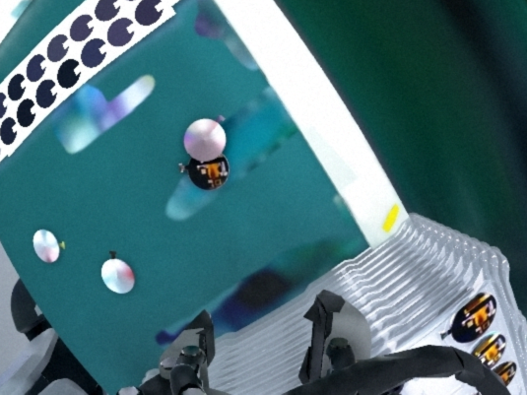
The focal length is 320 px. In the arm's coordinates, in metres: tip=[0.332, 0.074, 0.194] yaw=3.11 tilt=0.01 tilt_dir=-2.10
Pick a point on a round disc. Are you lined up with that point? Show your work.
Round disc: pixel (200, 141)
Going straight down, the gripper lands at: (261, 239)
Gap right in the image ≈ -0.064 m
Gap up in the image ≈ 0.109 m
Image right, in the arm's axes = (cos(yaw), sin(yaw)) = (cos(3.11), sin(3.11)) = (-1.000, 0.032)
Image up, in the arm's axes = (-sin(yaw), cos(yaw)) = (-0.032, -1.000)
Move = gap right × image right + gap up × image up = -0.064 × (-1.000, 0.032) + 0.109 × (-0.032, -1.000) = (0.061, -0.111) m
New position = tip + move = (0.332, 0.074) + (0.061, -0.111) = (0.393, -0.037) m
Distance to move = √(0.061² + (-0.111)²) = 0.127 m
Lined up (within 0.02 m)? 0.127 ≥ 0.02, so no
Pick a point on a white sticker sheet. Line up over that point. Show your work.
White sticker sheet: pixel (122, 1)
Going straight down, the gripper lands at: (261, 239)
Gap right in the image ≈ -0.170 m
Gap up in the image ≈ 0.282 m
Image right, in the arm's axes = (cos(yaw), sin(yaw)) = (cos(3.11), sin(3.11)) = (-1.000, 0.032)
Image up, in the arm's axes = (-sin(yaw), cos(yaw)) = (-0.032, -1.000)
Move = gap right × image right + gap up × image up = -0.170 × (-1.000, 0.032) + 0.282 × (-0.032, -1.000) = (0.161, -0.287) m
New position = tip + move = (0.332, 0.074) + (0.161, -0.287) = (0.493, -0.213) m
Distance to move = √(0.161² + (-0.287)²) = 0.329 m
Lined up to begin with (within 0.02 m)? 0.329 ≥ 0.02, so no
